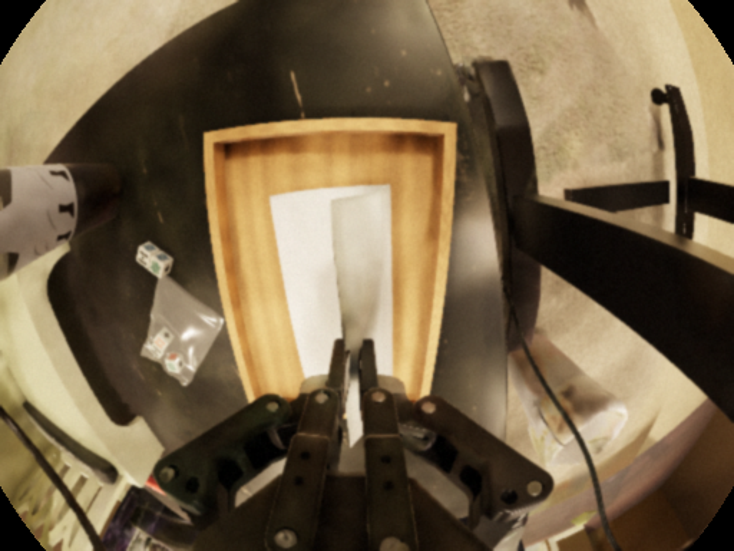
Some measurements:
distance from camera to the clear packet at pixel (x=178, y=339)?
The clear packet at pixel (x=178, y=339) appears at a camera distance of 23.2 cm.
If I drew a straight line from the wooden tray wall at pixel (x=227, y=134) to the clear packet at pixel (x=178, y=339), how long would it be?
Going straight from the wooden tray wall at pixel (x=227, y=134) to the clear packet at pixel (x=178, y=339) covers 19.0 cm.
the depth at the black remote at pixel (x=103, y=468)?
The camera depth at the black remote at pixel (x=103, y=468) is 21.6 cm.
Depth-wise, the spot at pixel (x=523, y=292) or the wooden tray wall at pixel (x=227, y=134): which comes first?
Between the spot at pixel (x=523, y=292) and the wooden tray wall at pixel (x=227, y=134), the one that comes first in depth is the wooden tray wall at pixel (x=227, y=134).
